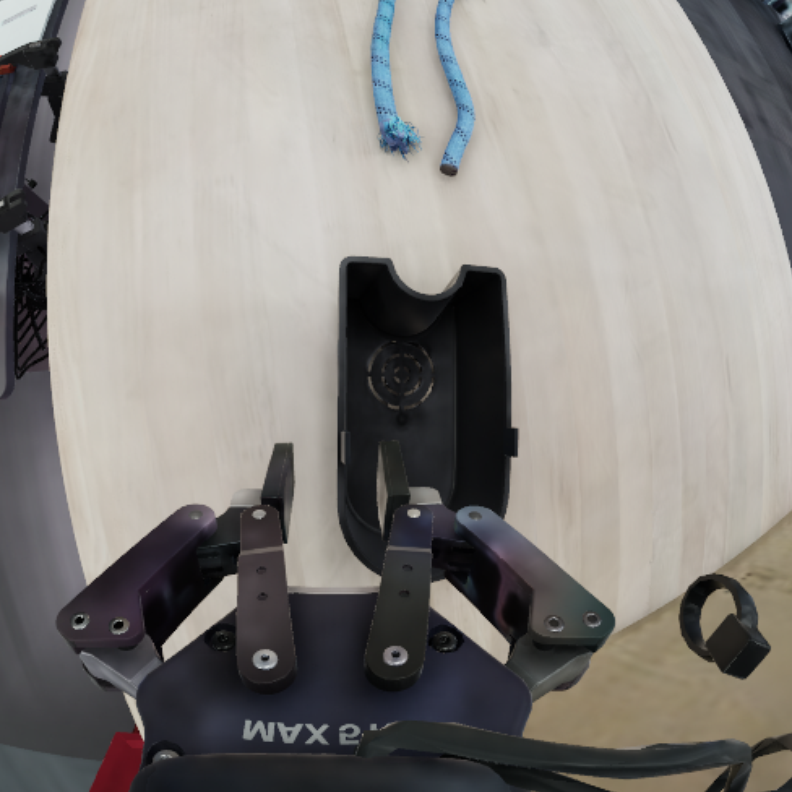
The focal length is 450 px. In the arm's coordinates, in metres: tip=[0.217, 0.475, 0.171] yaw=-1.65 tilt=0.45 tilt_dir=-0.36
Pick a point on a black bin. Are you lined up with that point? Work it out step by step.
Black bin: pixel (442, 443)
Where the gripper would land: (314, 439)
Error right in the picture ≈ 0.083 m
Error up in the picture ≈ -0.004 m
Picture right, in the arm's axes = (cos(yaw), sin(yaw)) = (cos(-1.65), sin(-1.65)) = (-0.079, -0.997)
Picture up, in the arm's axes = (-sin(yaw), cos(yaw)) = (0.997, -0.079)
Move = error right · picture right + error up · picture up = 0.083 · (-0.079, -0.997) + (-0.004) · (0.997, -0.079) = (-0.011, -0.082) m
New position = tip + move = (0.217, 0.475) + (-0.011, -0.082) = (0.206, 0.393) m
Distance to move = √((-0.011)² + (-0.082)²) = 0.083 m
Lined up (within 0.02 m)? 0.083 ≥ 0.02, so no
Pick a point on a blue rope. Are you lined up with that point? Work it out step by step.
Blue rope: pixel (380, 30)
Where the gripper would land: (314, 439)
Error right in the picture ≈ 0.048 m
Error up in the picture ≈ 0.317 m
Picture right, in the arm's axes = (cos(yaw), sin(yaw)) = (cos(-1.65), sin(-1.65)) = (-0.079, -0.997)
Picture up, in the arm's axes = (-sin(yaw), cos(yaw)) = (0.997, -0.079)
Move = error right · picture right + error up · picture up = 0.048 · (-0.079, -0.997) + 0.317 · (0.997, -0.079) = (0.312, -0.073) m
New position = tip + move = (0.217, 0.475) + (0.312, -0.073) = (0.529, 0.402) m
Distance to move = √(0.312² + (-0.073)²) = 0.320 m
Lined up (within 0.02 m)? 0.320 ≥ 0.02, so no
